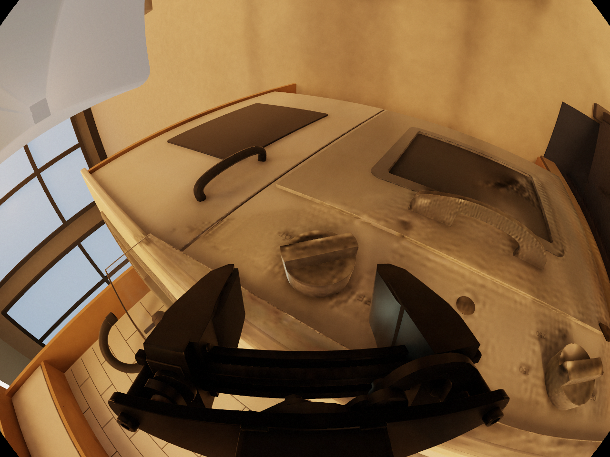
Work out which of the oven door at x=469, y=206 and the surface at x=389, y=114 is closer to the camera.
The oven door at x=469, y=206.
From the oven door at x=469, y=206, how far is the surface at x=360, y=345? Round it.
~12 cm.
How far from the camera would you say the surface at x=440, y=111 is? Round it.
~43 cm.
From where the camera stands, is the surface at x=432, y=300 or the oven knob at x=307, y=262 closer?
The surface at x=432, y=300.
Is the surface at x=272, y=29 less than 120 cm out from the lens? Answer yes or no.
Yes.
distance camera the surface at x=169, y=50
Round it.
~74 cm.
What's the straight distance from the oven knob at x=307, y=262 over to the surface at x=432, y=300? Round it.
~8 cm.
